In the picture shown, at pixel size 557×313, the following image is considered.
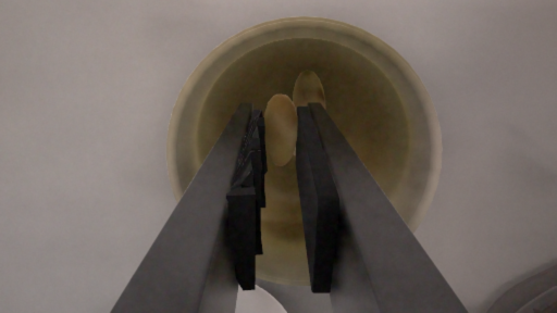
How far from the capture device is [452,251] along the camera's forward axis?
0.433 feet

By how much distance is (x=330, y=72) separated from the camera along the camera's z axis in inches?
4.39

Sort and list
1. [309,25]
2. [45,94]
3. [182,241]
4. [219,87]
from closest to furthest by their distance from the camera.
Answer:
[182,241], [309,25], [219,87], [45,94]

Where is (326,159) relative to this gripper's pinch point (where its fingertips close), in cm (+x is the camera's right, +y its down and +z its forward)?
(0.8, 0.6, -3.6)

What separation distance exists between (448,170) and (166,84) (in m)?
0.13

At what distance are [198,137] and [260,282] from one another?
0.08 meters

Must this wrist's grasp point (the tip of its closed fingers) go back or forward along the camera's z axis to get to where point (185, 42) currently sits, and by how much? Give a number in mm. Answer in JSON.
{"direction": "forward", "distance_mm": 37}

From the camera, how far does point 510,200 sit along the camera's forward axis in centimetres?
12.5

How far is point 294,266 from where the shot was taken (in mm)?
84

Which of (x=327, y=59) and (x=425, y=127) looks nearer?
(x=425, y=127)

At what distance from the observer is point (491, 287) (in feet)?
0.44

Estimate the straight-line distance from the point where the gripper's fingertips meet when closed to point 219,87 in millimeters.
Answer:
35

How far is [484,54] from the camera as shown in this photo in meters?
0.12

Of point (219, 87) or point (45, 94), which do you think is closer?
point (219, 87)

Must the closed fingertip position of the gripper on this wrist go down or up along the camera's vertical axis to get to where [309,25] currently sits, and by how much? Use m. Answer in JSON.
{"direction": "up", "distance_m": 0.024}

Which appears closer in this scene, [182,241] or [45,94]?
[182,241]

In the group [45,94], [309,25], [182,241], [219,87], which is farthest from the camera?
[45,94]

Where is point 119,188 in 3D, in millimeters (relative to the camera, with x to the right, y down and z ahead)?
(-76, 15, 139)

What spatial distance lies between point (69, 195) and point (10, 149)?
0.114 ft

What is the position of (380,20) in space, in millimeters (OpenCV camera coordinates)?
(40, -54, 116)

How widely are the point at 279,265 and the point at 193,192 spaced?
5.2 cm

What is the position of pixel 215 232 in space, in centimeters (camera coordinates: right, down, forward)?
(-0.7, 0.9, 3.3)

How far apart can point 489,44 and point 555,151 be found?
0.05 m

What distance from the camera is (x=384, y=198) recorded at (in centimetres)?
3.9

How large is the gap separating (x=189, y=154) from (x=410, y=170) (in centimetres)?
6.4

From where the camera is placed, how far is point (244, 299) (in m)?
0.11

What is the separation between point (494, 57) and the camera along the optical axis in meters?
0.12
